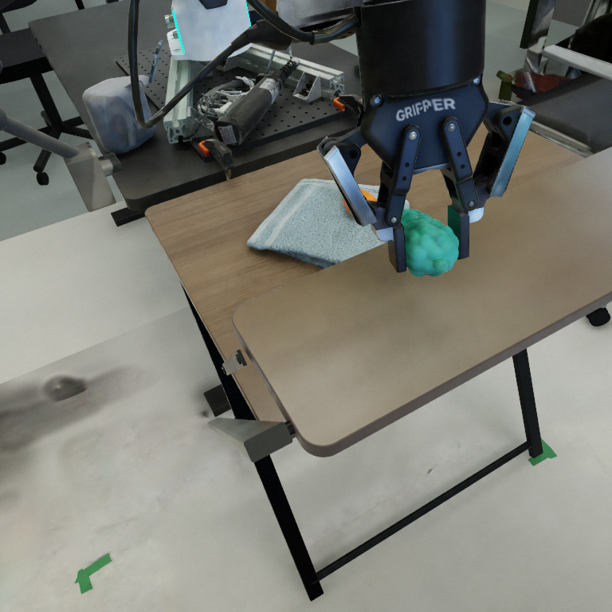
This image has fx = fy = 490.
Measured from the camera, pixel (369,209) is 33.1 cm away.
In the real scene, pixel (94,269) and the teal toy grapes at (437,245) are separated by 165.5 cm, point to point.
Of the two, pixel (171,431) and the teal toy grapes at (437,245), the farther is pixel (171,431).
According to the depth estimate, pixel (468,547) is 103.7 cm from the camera.
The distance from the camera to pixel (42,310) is 163.5 cm.
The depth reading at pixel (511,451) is 112.4 cm.
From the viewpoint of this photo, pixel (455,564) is 101.6 cm away.
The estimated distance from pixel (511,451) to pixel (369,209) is 98.4 cm.
